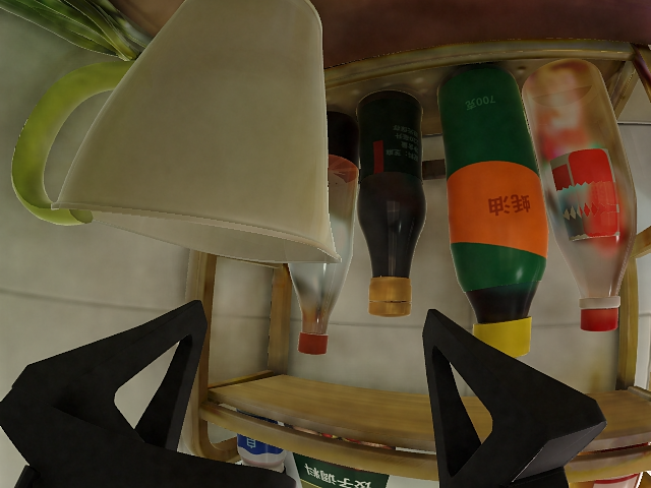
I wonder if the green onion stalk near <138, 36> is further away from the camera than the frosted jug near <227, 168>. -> Yes
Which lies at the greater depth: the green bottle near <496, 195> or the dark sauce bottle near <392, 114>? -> The dark sauce bottle
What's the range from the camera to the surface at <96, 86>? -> 0.144 m
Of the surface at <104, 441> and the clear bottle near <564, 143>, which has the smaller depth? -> The surface at <104, 441>
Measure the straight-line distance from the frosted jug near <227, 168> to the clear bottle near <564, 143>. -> 0.230 m
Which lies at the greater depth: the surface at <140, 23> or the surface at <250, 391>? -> The surface at <250, 391>
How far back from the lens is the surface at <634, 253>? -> 0.189 m
